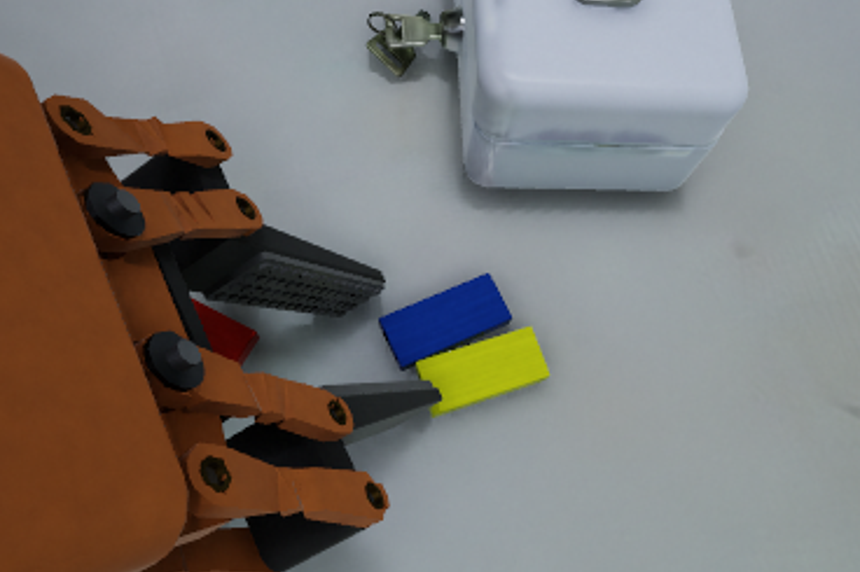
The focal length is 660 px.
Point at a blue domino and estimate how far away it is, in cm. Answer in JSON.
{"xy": [426, 335], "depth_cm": 22.3}
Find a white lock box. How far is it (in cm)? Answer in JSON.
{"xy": [646, 45], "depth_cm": 20.8}
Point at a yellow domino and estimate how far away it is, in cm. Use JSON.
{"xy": [454, 381], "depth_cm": 22.0}
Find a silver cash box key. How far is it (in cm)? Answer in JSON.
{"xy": [407, 36], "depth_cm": 24.7}
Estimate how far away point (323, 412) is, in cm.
13.5
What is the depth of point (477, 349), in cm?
22.4
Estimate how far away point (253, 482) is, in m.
0.107
